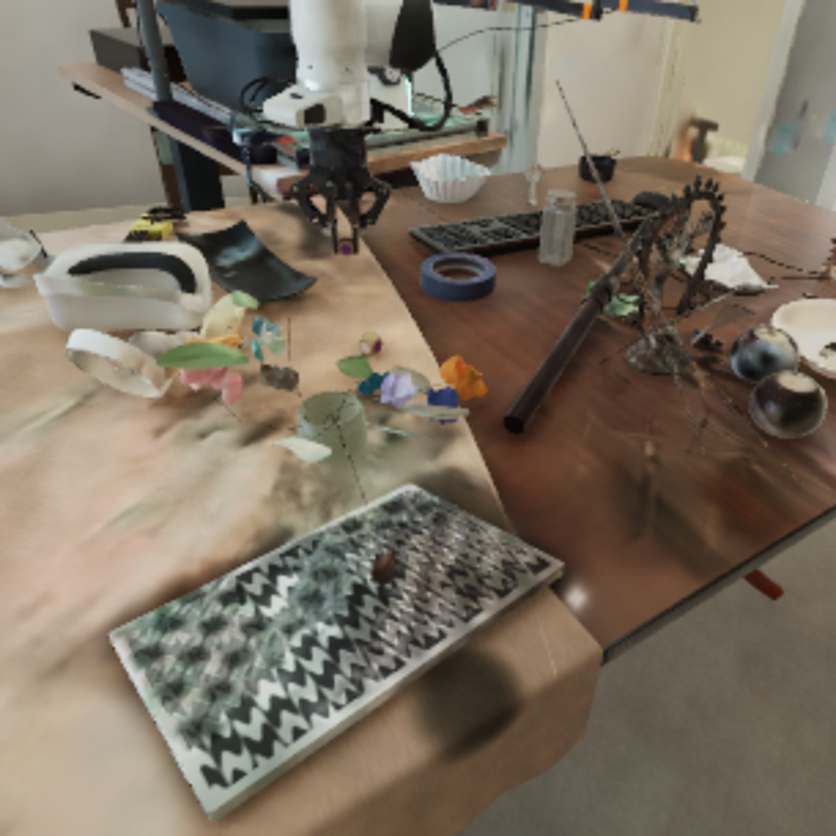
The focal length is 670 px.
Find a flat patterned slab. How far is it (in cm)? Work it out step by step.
Position in the image: (256, 705)
Opposite edges: (159, 730), (465, 512)
Span in pixels = √((465 − 159)² + (730 − 512)²) = 376 px
Actual span ≈ 25.9 cm
Depth = focal length × actual span ÷ span in pixels = 670 × 25.9 ÷ 376 = 46.2 cm
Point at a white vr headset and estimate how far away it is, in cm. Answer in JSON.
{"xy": [91, 286], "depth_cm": 67.9}
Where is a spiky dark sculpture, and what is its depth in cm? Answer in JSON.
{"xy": [664, 250], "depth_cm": 74.9}
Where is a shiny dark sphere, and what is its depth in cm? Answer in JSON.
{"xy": [763, 349], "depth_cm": 77.5}
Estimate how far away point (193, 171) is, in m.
2.162
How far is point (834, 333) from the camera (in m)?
0.918
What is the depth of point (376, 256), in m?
1.050
